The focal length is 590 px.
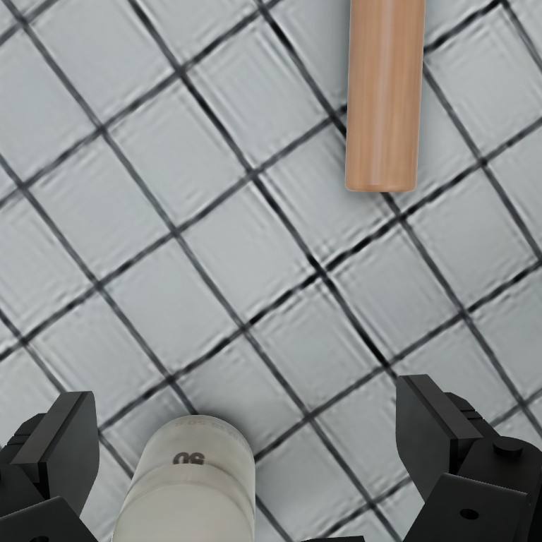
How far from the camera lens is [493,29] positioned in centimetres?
22.5

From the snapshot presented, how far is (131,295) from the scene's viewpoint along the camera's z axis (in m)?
0.24

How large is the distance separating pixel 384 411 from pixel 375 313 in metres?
0.04

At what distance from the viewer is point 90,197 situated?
231 millimetres

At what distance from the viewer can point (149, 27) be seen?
222mm

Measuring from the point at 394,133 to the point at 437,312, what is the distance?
7.9cm

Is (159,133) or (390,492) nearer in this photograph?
(159,133)

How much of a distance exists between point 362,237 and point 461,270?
43 mm

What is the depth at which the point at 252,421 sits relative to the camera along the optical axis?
0.25 meters

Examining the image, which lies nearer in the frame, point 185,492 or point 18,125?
point 185,492

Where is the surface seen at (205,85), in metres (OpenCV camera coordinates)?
(-0.025, -0.071, 0.226)

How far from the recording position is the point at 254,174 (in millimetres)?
231

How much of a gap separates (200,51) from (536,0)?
12.8 cm

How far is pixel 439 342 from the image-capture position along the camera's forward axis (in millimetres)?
244

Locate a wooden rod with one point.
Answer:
(399, 58)

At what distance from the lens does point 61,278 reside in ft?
0.77

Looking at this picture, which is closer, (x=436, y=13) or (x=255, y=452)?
(x=436, y=13)

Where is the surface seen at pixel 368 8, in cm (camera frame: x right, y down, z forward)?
(3.3, -8.8, 20.1)

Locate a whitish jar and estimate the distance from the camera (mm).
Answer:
(213,442), 222 mm
